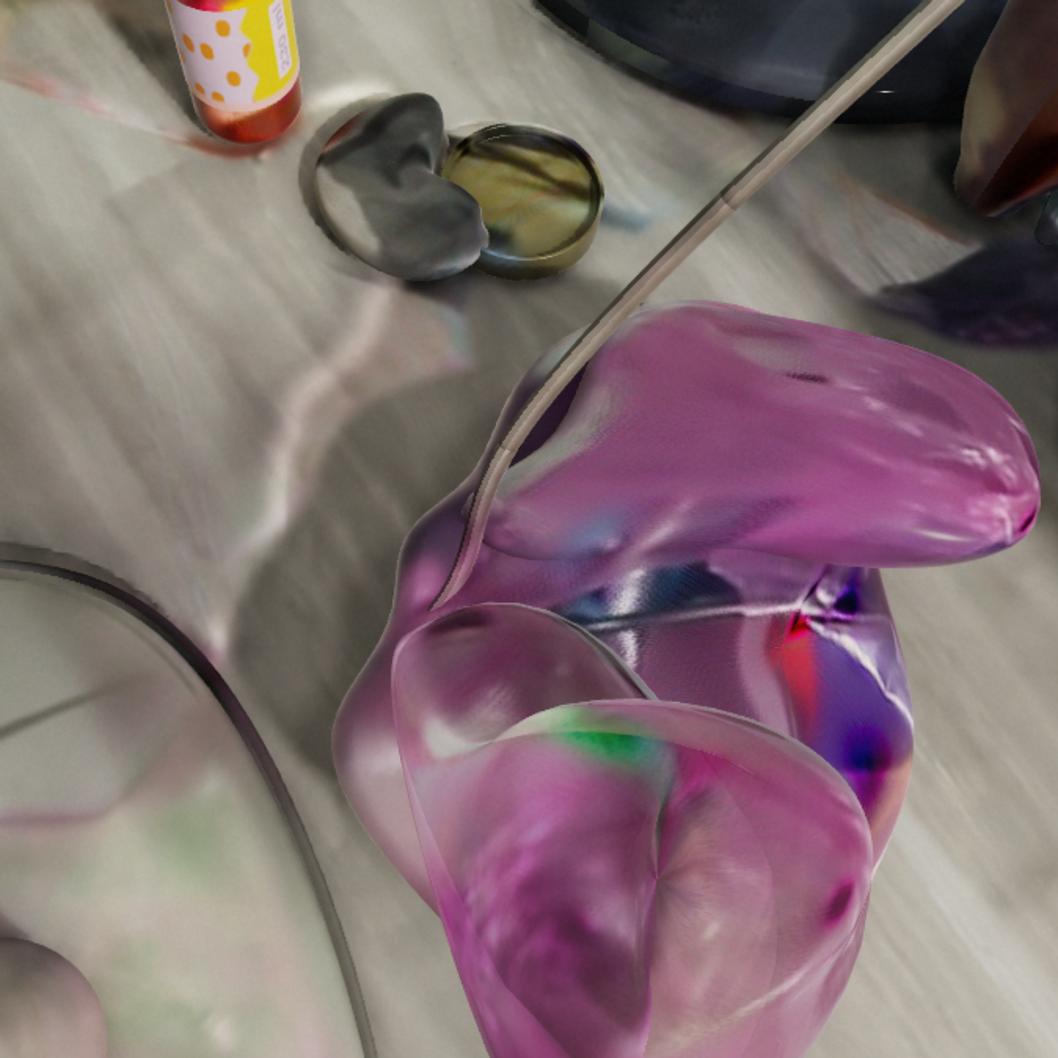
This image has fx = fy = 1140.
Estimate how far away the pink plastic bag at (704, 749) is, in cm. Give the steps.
Actual span: about 17.2 cm
Opposite edges: (387, 621), (894, 826)
Apparent span = sqrt((894 - 387)^2 + (826 - 621)^2) = 547 px
Distance = focal length * actual span / apparent span = 1140 * 17.2 / 547 = 35.8 cm
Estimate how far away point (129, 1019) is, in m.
0.34
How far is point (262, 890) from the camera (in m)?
0.38
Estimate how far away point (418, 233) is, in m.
0.46
